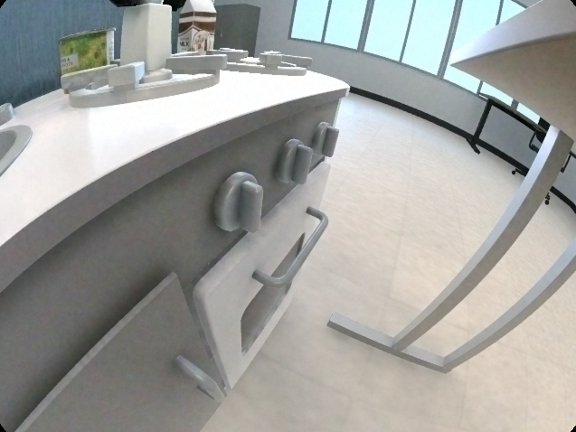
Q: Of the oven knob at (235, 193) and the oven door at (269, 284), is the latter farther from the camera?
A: yes
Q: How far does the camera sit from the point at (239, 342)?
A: 260mm
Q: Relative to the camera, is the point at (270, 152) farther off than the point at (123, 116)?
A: yes
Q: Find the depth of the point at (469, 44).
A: 125mm
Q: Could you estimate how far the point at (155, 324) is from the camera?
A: 99mm
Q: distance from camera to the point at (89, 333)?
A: 74mm
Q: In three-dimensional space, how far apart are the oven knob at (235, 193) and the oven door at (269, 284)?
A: 97mm
